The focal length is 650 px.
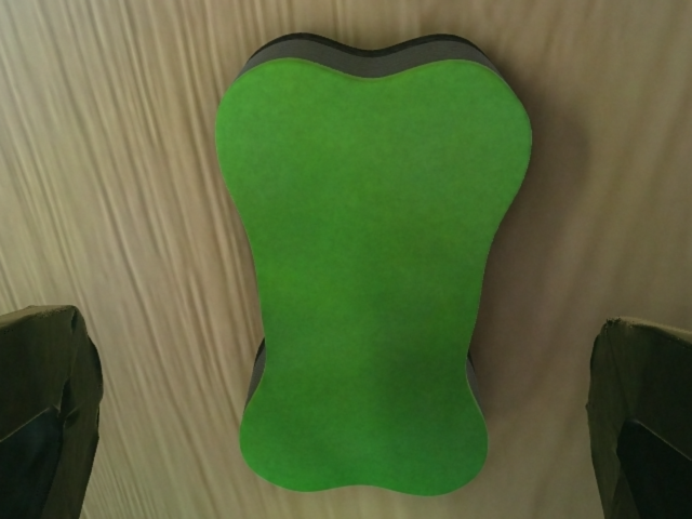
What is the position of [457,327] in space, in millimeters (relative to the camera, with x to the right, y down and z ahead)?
(16, 10, 92)

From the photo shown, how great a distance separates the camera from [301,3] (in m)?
0.091

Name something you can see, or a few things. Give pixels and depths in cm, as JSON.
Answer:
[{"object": "green eraser", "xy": [411, 213], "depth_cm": 8.4}]

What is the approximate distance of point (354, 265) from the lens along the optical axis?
3.47 inches

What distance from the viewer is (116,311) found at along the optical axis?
11.6 centimetres

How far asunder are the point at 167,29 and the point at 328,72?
0.031 metres

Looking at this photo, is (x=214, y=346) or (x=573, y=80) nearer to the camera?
(x=573, y=80)

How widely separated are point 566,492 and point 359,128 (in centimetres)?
9.3

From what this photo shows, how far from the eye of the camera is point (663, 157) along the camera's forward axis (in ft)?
0.327

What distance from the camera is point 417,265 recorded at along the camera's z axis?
88mm

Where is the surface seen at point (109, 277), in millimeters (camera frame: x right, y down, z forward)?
(-41, 3, 112)

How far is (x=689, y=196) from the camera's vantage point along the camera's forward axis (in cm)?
10.2

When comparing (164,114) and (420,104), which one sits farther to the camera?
(164,114)

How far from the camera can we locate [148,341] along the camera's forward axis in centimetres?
11.8

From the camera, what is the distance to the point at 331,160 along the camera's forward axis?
0.081 meters

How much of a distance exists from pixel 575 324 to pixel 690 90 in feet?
0.138

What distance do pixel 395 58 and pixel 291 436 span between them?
0.192 feet
